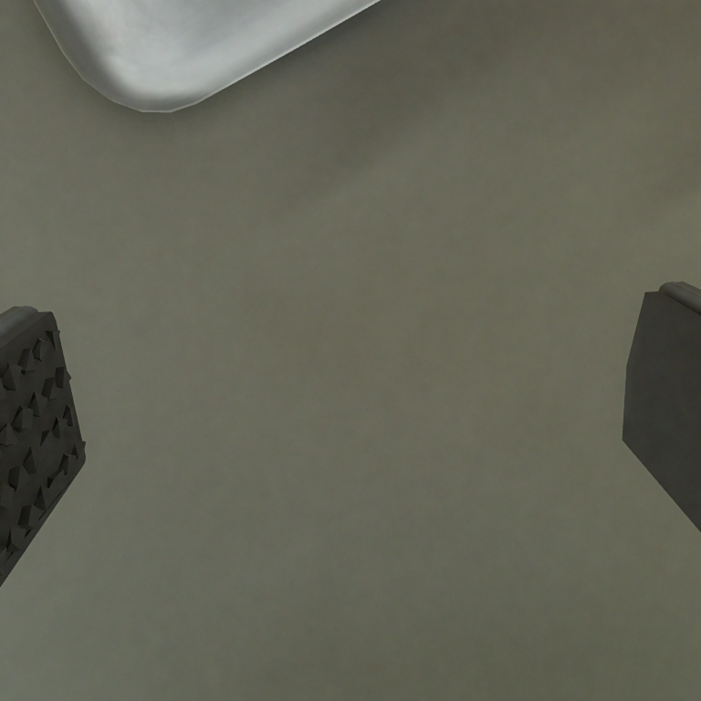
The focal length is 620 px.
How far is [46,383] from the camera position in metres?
0.083

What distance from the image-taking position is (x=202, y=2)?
137 mm

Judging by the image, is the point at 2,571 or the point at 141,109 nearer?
the point at 2,571

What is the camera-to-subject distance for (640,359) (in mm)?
89

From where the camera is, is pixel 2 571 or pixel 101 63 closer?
pixel 2 571

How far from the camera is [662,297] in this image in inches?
3.32

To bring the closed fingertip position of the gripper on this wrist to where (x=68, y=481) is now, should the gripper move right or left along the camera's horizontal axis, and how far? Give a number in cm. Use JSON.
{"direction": "left", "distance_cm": 4.1}

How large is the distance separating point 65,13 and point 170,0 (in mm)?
23

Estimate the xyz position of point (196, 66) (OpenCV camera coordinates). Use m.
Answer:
(-0.032, -0.060, 0.130)

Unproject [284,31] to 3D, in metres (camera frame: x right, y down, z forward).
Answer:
(-0.014, -0.066, 0.128)

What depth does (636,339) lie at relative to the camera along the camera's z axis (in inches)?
3.56

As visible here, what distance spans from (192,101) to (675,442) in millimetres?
113

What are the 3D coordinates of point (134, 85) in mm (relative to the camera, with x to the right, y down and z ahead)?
(-46, -56, 130)

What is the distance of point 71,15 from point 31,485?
3.99 inches

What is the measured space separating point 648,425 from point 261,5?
0.112 m

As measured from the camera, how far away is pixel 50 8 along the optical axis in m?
0.128

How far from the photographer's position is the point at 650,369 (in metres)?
0.086

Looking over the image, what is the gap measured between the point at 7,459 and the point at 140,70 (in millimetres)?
92

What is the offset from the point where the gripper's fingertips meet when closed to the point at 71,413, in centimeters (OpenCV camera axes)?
(-4.1, 0.5, -0.3)

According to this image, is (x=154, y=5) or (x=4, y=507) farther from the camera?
(x=154, y=5)

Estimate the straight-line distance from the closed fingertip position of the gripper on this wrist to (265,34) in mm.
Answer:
81

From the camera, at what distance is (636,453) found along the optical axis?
0.091m

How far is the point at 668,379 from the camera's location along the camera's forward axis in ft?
0.267

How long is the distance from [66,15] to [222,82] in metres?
0.035

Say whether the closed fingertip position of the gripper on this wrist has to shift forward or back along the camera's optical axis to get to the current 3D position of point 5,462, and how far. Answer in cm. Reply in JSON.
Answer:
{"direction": "back", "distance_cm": 1.9}
